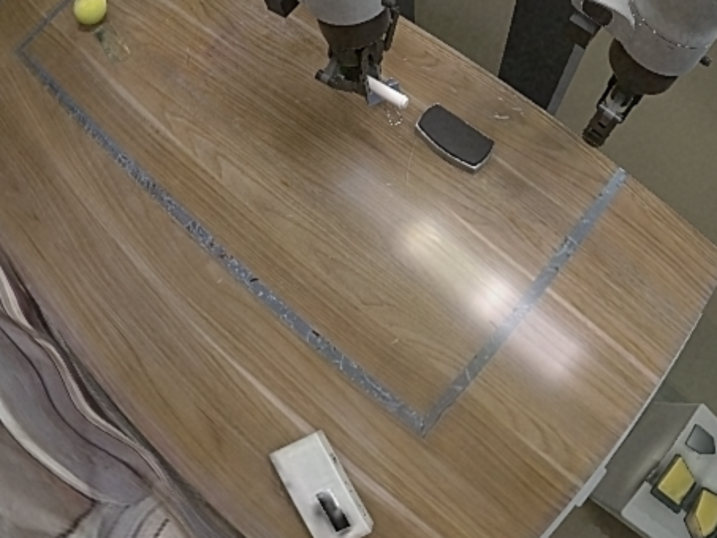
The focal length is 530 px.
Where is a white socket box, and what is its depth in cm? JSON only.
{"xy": [339, 505], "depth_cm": 55.6}
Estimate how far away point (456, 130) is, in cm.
71.8
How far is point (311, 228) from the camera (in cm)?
71.8
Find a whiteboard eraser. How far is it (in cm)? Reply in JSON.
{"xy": [474, 157], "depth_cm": 70.3}
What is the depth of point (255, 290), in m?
0.697
